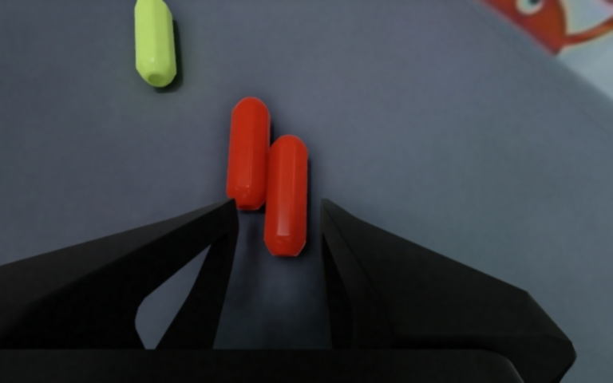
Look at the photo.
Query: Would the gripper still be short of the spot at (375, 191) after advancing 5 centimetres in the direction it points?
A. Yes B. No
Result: B
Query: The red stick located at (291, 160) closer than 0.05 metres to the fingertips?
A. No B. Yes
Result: B
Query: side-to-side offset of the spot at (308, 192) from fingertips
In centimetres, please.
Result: right 1.2 centimetres
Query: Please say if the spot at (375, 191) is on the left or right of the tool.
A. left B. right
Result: B
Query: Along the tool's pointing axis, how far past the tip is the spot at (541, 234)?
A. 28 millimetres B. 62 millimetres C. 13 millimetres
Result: C
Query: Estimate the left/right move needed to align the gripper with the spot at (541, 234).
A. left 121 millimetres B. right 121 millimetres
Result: B
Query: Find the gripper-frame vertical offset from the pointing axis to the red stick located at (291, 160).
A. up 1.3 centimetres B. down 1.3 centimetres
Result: A
